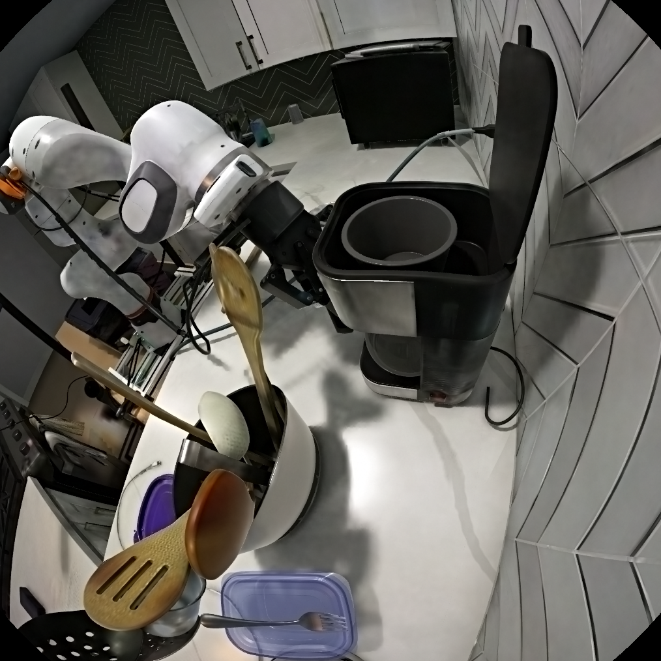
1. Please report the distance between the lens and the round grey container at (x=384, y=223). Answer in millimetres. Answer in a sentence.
The distance from the camera to the round grey container at (x=384, y=223) is 296 millimetres.
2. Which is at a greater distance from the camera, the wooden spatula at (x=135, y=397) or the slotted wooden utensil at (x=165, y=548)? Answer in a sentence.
Of the wooden spatula at (x=135, y=397) and the slotted wooden utensil at (x=165, y=548), the camera is farther from the wooden spatula.
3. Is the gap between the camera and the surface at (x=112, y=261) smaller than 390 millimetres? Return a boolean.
false
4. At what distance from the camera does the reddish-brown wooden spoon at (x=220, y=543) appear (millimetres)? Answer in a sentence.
The range from the camera to the reddish-brown wooden spoon at (x=220, y=543) is 147 millimetres.
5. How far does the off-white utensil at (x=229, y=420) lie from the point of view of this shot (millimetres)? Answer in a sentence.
In this image, the depth of the off-white utensil at (x=229, y=420) is roughly 260 millimetres.
